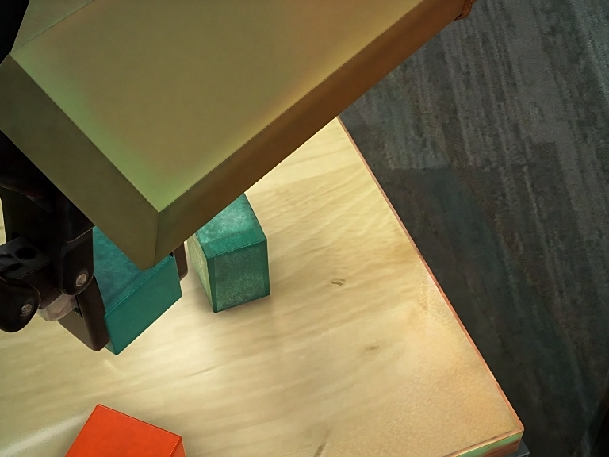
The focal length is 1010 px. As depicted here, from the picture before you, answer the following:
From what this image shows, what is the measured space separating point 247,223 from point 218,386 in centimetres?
6.9

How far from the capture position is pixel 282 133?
168mm

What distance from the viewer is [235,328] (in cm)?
43.9

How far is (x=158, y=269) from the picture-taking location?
0.332 metres

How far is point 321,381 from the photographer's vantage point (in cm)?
42.2

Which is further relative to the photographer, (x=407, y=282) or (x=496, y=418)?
(x=407, y=282)

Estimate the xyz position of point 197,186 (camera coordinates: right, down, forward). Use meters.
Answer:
(-0.016, -0.006, 0.152)

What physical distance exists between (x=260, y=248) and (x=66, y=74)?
27.3 centimetres

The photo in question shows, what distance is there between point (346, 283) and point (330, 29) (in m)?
0.288

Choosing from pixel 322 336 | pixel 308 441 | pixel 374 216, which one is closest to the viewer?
pixel 308 441

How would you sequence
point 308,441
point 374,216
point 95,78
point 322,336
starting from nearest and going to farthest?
point 95,78 < point 308,441 < point 322,336 < point 374,216

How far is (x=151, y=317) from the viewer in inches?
13.52

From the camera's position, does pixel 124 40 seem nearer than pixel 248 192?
Yes

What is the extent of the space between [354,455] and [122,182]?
27.3cm

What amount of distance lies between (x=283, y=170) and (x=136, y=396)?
139 millimetres

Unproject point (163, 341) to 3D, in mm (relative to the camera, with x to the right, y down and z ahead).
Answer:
(-60, 49, 435)

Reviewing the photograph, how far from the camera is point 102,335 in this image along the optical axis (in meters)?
0.326

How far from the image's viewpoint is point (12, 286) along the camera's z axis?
0.272 meters

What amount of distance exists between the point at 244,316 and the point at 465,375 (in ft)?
0.321

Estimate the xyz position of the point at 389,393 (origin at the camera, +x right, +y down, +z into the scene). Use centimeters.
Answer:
(3.5, 6.8, 41.8)

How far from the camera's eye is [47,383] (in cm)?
42.2

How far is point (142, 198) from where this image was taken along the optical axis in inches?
5.82

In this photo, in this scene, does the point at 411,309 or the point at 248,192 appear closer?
the point at 411,309
